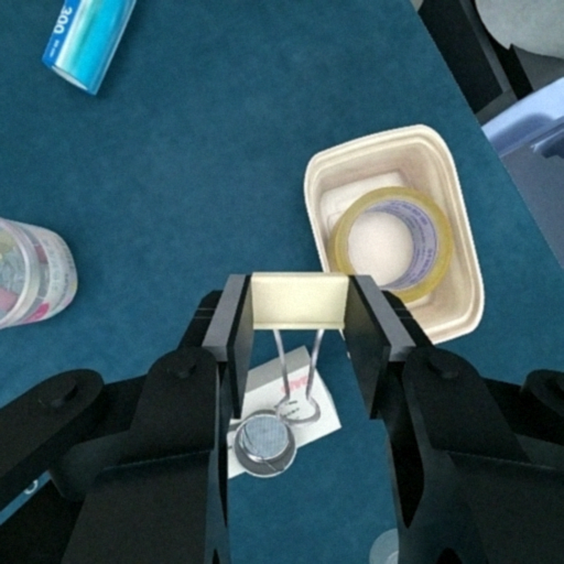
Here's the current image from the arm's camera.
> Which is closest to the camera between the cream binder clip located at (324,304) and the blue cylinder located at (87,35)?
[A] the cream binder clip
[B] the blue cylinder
A
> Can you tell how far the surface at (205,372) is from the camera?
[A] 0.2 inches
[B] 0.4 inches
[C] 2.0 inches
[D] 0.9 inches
C
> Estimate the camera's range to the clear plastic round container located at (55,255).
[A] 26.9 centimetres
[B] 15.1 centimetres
A
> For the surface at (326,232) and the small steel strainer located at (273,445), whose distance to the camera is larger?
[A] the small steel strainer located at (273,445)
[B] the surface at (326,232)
B
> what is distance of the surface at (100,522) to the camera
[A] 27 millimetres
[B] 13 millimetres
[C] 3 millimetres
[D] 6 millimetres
A
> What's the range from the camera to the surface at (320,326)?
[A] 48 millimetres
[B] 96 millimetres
B
